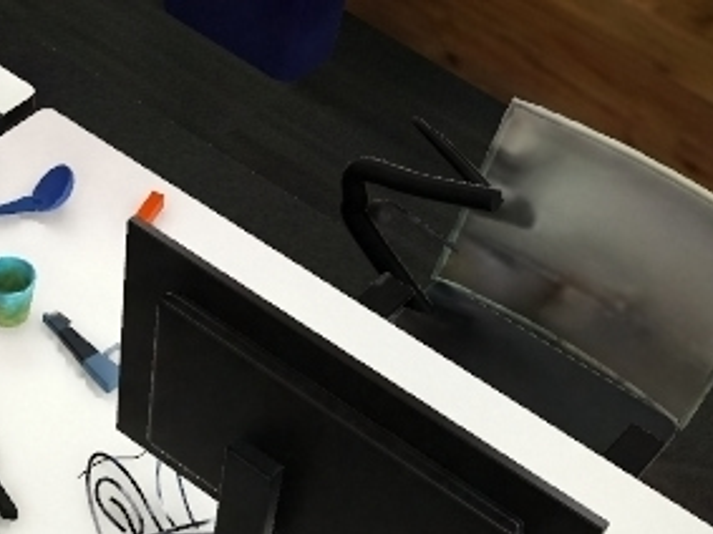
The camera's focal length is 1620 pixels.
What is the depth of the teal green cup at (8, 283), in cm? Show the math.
Actual size ≈ 9.5 cm
Edges: (8, 256), (8, 326)
Size in the image = 326 - 256 = 70 px
Distance from the camera = focal length × actual size / size in the image = 1620 × 9.5 / 70 = 219.9 cm
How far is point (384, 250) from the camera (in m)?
2.621
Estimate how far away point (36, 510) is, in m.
2.035
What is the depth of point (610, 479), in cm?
212.9
